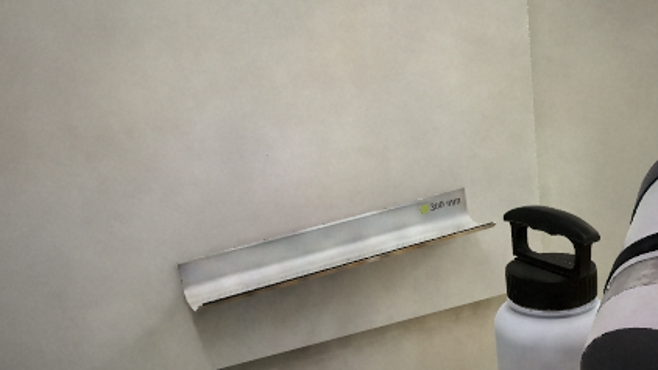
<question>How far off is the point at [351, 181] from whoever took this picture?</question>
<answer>81.6 centimetres or so.</answer>
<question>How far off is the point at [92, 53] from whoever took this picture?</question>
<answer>70.7 centimetres or so.</answer>
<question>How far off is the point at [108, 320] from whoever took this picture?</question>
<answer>74.9 centimetres or so.</answer>
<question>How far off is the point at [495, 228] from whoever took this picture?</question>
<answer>88.8 centimetres or so.</answer>
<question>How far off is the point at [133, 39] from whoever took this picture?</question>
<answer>71.7 centimetres or so.</answer>
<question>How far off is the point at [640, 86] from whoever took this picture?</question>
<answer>96.3 centimetres or so.</answer>
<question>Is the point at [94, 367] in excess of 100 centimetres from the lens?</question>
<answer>No.</answer>
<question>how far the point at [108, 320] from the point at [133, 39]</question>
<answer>It comes to 25.1 centimetres.</answer>
